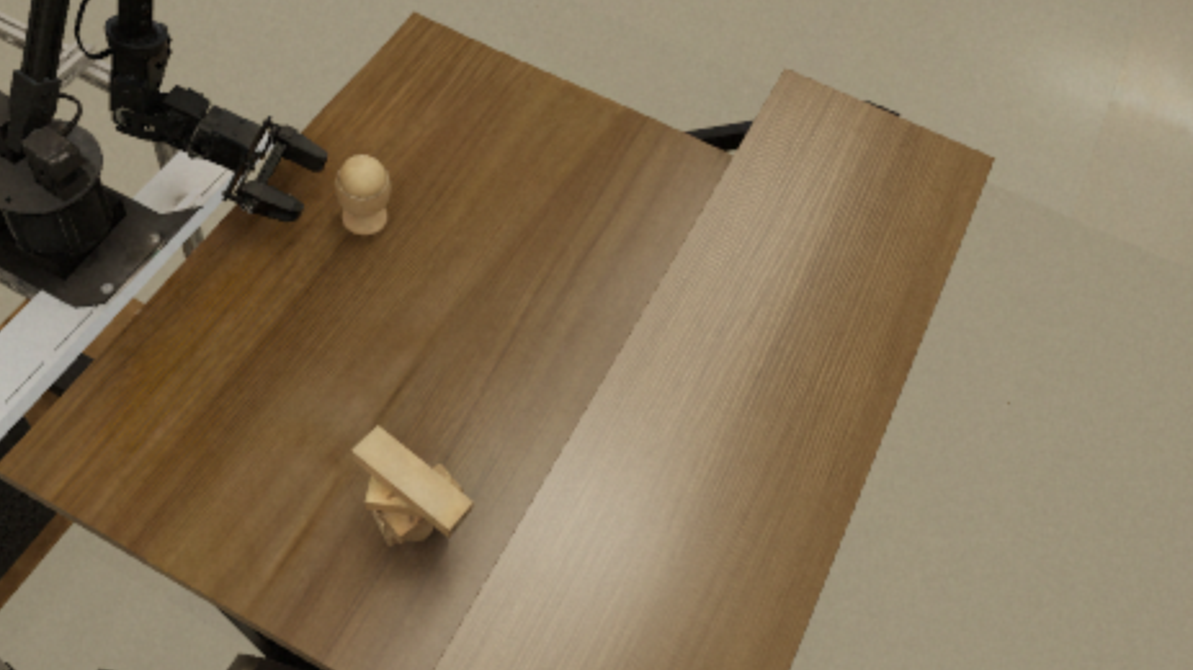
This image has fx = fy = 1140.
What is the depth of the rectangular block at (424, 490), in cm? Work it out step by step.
Real size ≈ 9.7 cm
Opposite edges: (363, 440), (463, 522)
Size in pixels = √((463 - 363)² + (522 - 440)²) = 129 px
Depth = focal length × real size / size in pixels = 1140 × 9.7 / 129 = 85.7 cm
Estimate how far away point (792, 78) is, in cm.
103.5
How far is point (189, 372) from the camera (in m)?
0.965
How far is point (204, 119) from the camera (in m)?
0.995
